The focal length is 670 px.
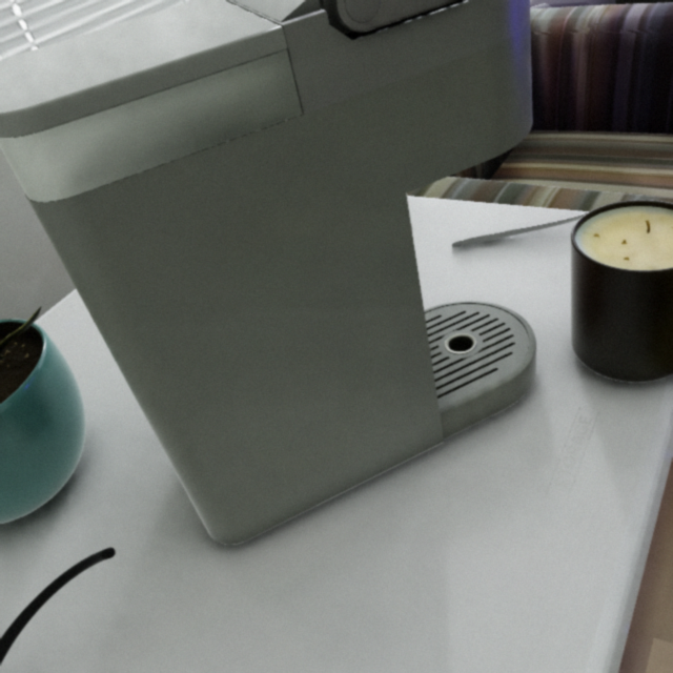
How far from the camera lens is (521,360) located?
1.565 ft

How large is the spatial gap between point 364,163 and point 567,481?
0.242 metres

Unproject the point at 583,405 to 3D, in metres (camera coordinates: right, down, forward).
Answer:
(0.174, 0.049, 0.471)

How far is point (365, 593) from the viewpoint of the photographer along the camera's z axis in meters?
0.395

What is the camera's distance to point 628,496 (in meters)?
0.409

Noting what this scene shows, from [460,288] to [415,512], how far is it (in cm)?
24.0

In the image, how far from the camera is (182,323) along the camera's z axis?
33.3 centimetres

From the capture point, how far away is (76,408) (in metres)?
0.491

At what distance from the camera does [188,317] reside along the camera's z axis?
13.10 inches

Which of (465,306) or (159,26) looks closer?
(159,26)

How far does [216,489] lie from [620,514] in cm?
24.4

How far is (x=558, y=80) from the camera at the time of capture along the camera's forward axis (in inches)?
52.19

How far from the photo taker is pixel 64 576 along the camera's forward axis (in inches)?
14.86

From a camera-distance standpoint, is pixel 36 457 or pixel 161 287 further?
pixel 36 457

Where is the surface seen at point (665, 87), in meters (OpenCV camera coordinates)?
(0.609, -0.461, 1.237)

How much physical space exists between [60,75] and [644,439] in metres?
0.398
